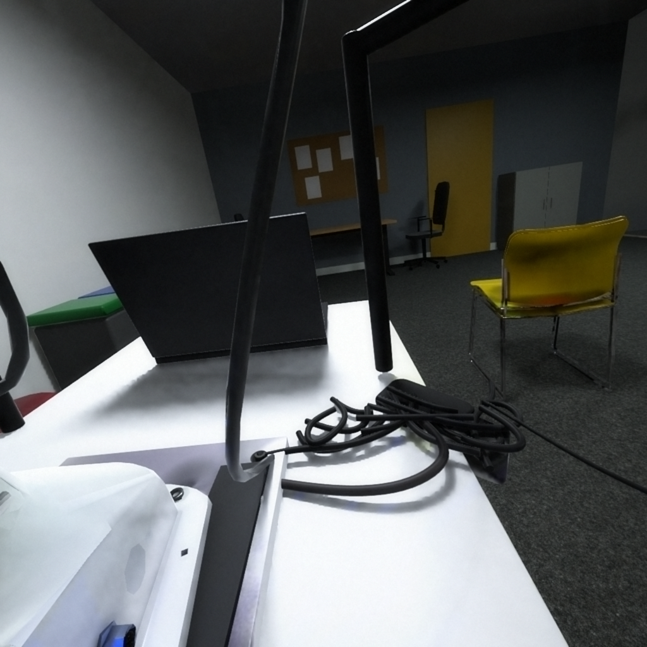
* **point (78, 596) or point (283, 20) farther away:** Point (78, 596).
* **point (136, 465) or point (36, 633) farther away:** Point (136, 465).
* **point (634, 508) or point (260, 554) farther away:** Point (634, 508).
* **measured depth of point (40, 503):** 5.9 inches.
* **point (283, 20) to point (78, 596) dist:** 9.3 inches.
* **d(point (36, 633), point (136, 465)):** 4.5 inches.
